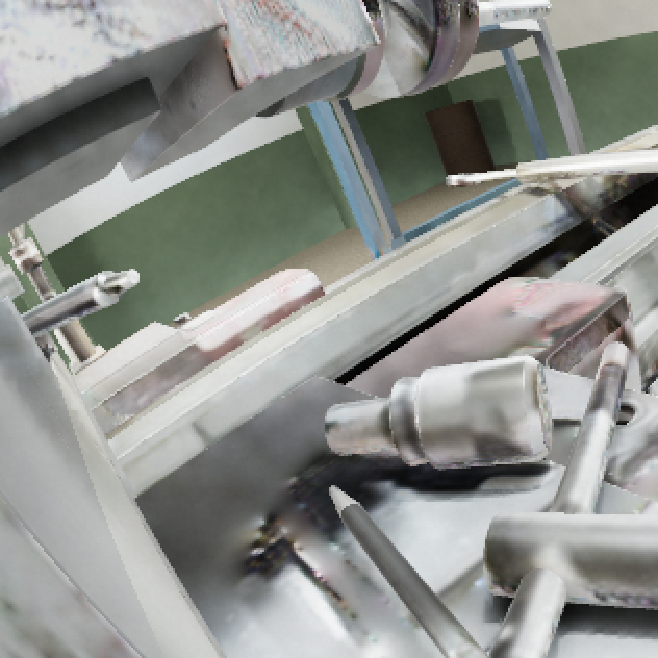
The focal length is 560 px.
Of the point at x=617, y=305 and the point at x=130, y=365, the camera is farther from the point at x=130, y=365.
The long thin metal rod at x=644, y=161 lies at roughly 49.3 cm from the camera.
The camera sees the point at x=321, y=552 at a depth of 14.5 cm.
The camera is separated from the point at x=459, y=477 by 15.2 cm.
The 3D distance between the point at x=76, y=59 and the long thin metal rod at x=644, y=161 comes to 55.6 cm.
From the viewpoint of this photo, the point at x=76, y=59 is 9.2 cm away.
